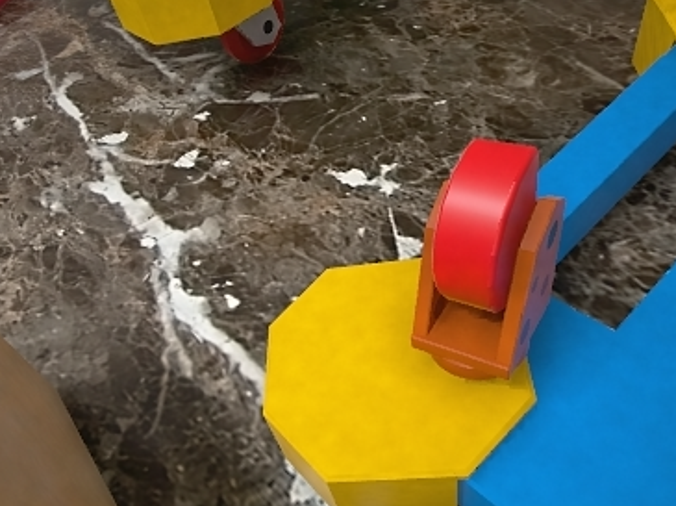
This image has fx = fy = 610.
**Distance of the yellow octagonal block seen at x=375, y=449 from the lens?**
11.2 centimetres.

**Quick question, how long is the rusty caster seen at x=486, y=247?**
Approximately 4.2 centimetres.

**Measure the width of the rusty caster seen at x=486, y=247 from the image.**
Around 2.4 centimetres, I'd say.

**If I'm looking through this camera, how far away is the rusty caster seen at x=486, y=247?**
Roughly 9.3 centimetres from the viewpoint.

